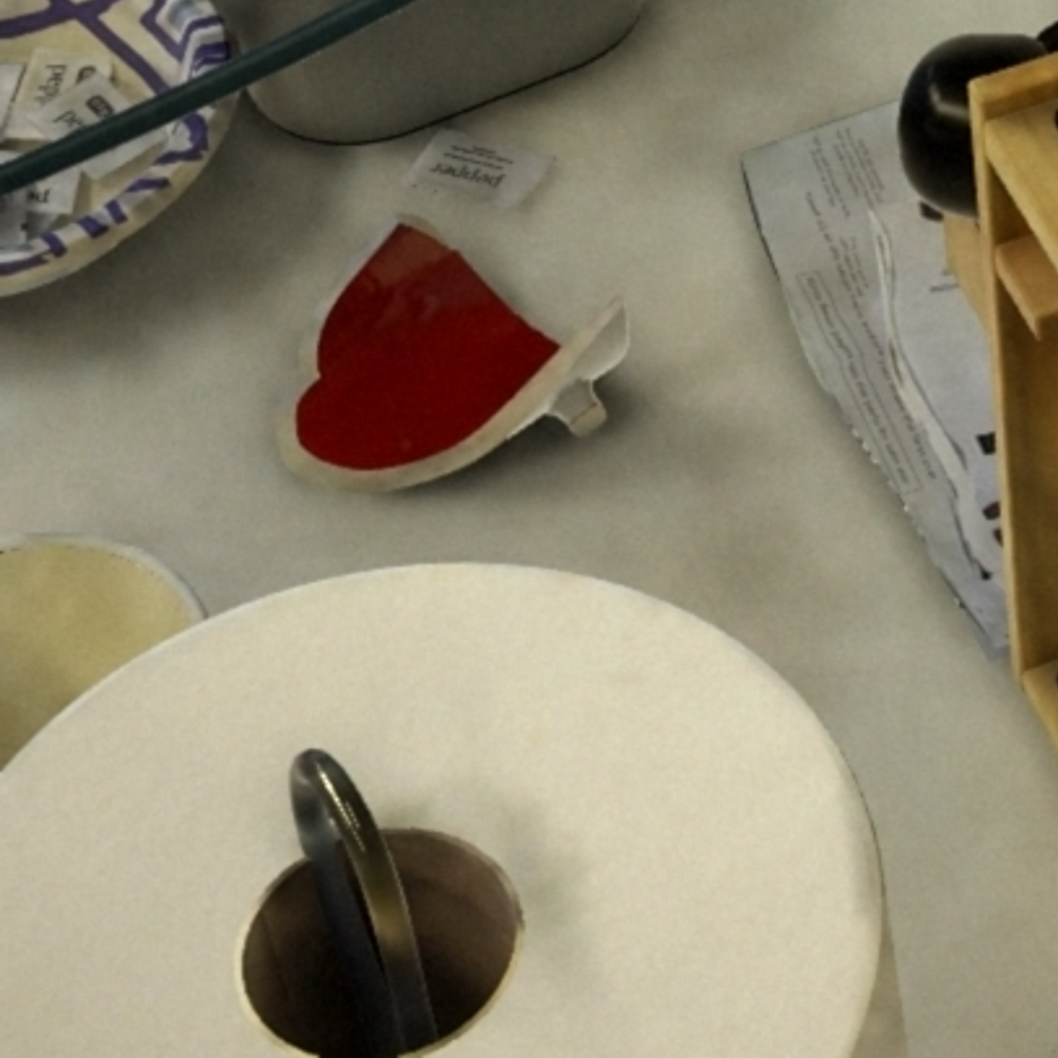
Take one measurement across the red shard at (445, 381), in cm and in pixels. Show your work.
Actual span: about 7.9 cm
Opposite edges: (309, 327), (583, 436)
Apparent span = sqrt((583 - 309)^2 + (436 - 327)^2) = 295 px
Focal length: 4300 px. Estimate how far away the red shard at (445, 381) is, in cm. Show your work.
Depth = focal length * actual span / apparent span = 4300 * 7.9 / 295 = 115.2 cm
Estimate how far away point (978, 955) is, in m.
1.01
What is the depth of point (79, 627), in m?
0.98
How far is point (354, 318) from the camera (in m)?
1.15
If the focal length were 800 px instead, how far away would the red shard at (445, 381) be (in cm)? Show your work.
Depth = focal length * actual span / apparent span = 800 * 7.9 / 295 = 21.4 cm
